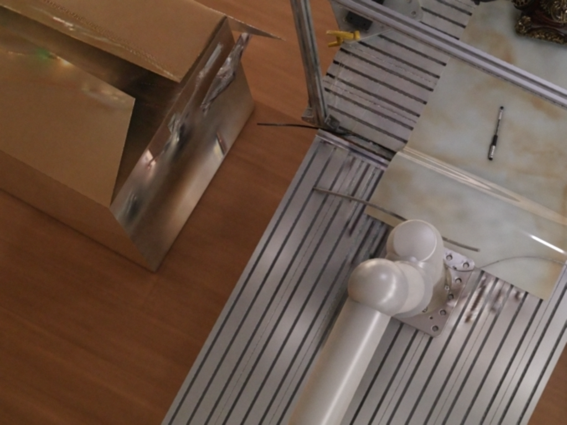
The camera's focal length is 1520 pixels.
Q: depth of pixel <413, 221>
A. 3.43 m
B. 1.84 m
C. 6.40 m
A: A
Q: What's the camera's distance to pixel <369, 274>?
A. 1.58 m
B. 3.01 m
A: B
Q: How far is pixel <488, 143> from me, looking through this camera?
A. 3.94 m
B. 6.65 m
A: A
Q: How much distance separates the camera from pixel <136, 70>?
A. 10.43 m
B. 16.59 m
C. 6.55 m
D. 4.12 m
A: D
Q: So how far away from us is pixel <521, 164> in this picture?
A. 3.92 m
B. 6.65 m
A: A
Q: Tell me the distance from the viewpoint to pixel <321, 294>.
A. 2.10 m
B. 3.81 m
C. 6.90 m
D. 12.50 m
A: B
